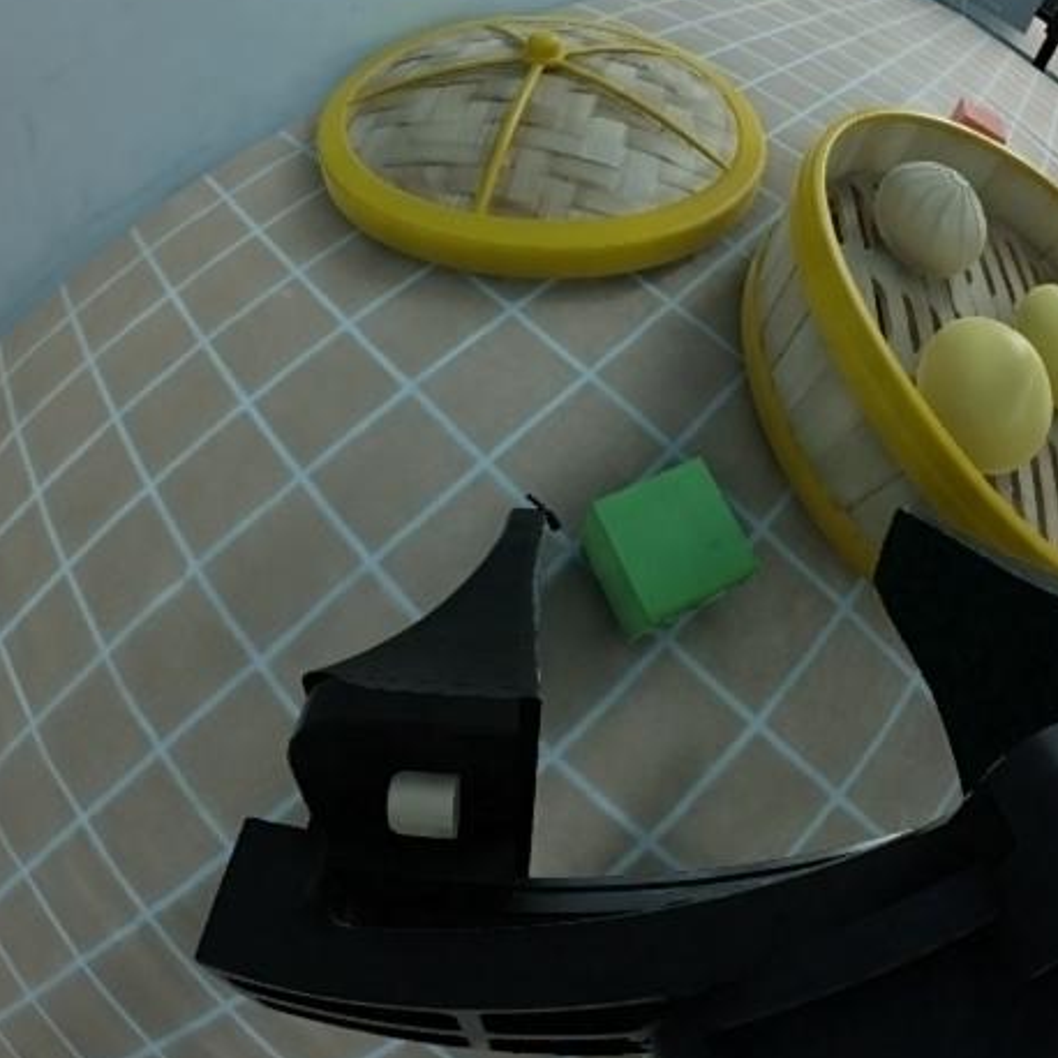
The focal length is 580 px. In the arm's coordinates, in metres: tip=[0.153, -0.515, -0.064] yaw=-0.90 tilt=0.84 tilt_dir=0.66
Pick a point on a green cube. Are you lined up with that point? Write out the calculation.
Green cube: at (664, 539)
Spot straight below the gripper: (702, 567)
Gap right in the image ≈ -0.009 m
Gap up in the image ≈ 0.007 m
Image right, in the arm's axes = (cos(yaw), sin(yaw)) = (cos(-0.90), sin(-0.90)) = (0.622, -0.783)
Image up, in the arm's axes = (-sin(yaw), cos(yaw)) = (0.783, 0.622)
Move = gap right · image right + gap up · image up = -0.009 · (0.622, -0.783) + 0.007 · (0.783, 0.622) = (0.000, 0.011) m
Goal = tip + move = (0.153, -0.515) + (0.000, 0.011) = (0.153, -0.504) m
Length of the move = √(0.000² + 0.011²) = 0.011 m
Lined up (within 0.02 m)? 0.011 < 0.02, so yes
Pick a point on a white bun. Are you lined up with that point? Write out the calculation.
White bun: at (932, 236)
Spot straight below the gripper: (702, 567)
Gap right in the image ≈ 0.104 m
Gap up in the image ≈ 0.117 m
Image right, in the arm's axes = (cos(yaw), sin(yaw)) = (cos(-0.90), sin(-0.90)) = (0.622, -0.783)
Image up, in the arm's axes = (-sin(yaw), cos(yaw)) = (0.783, 0.622)
Move = gap right · image right + gap up · image up = 0.104 · (0.622, -0.783) + 0.117 · (0.783, 0.622) = (0.156, -0.009) m
Goal = tip + move = (0.153, -0.515) + (0.156, -0.009) = (0.309, -0.524) m
Length of the move = √(0.156² + (-0.009)²) = 0.156 m
Lined up (within 0.02 m)? 0.156 ≥ 0.02, so no
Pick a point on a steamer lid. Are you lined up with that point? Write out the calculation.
Steamer lid: at (550, 135)
Spot straight below the gripper: (702, 567)
Gap right in the image ≈ -0.040 m
Gap up in the image ≈ 0.173 m
Image right, in the arm's axes = (cos(yaw), sin(yaw)) = (cos(-0.90), sin(-0.90)) = (0.622, -0.783)
Image up, in the arm's axes = (-sin(yaw), cos(yaw)) = (0.783, 0.622)
Move = gap right · image right + gap up · image up = -0.040 · (0.622, -0.783) + 0.173 · (0.783, 0.622) = (0.111, 0.139) m
Goal = tip + move = (0.153, -0.515) + (0.111, 0.139) = (0.264, -0.376) m
Length of the move = √(0.111² + 0.139²) = 0.178 m
Lined up (within 0.02 m)? 0.178 ≥ 0.02, so no
